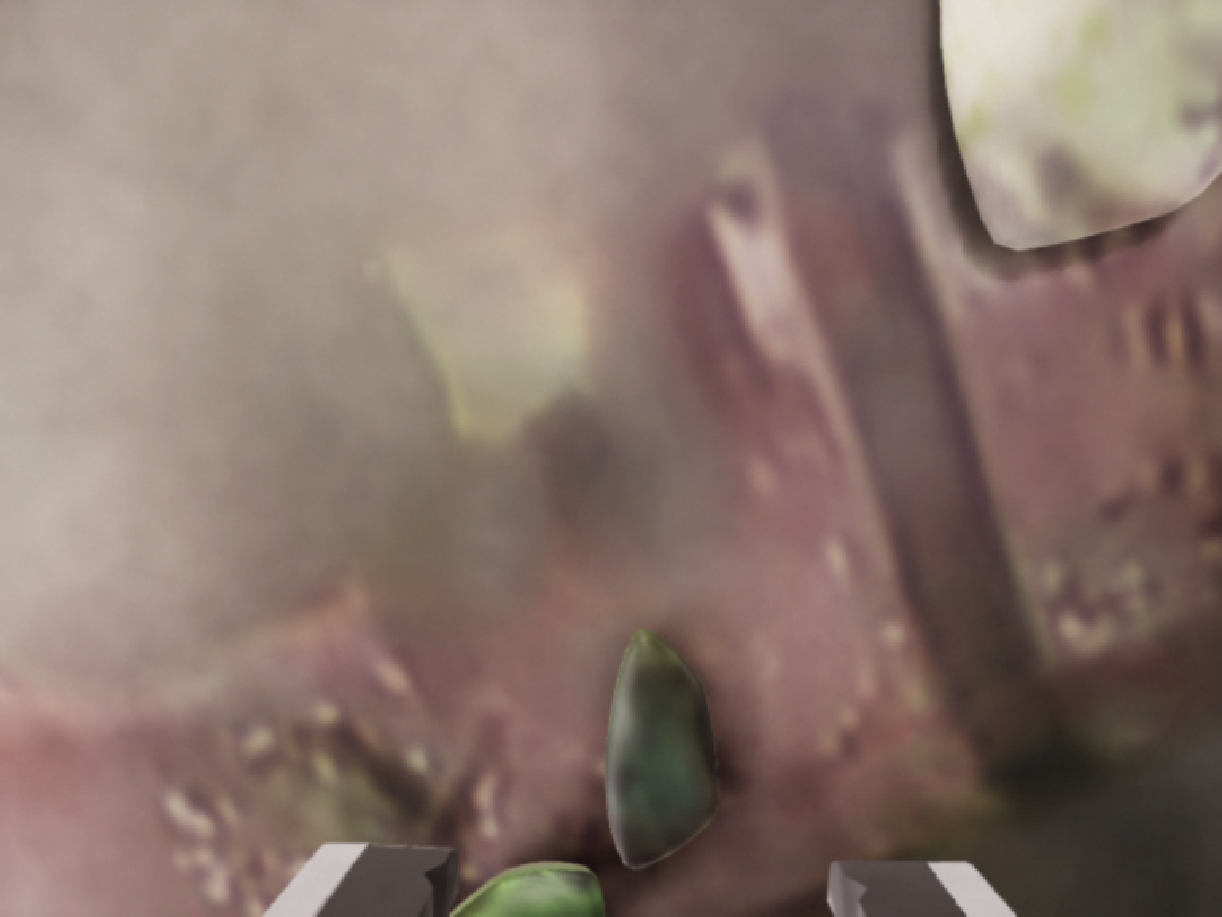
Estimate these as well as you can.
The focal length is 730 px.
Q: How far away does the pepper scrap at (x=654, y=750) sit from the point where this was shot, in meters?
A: 0.145 m
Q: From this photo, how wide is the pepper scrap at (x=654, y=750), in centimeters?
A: 2.2 cm
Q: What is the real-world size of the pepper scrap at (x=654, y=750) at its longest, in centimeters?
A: 4.6 cm
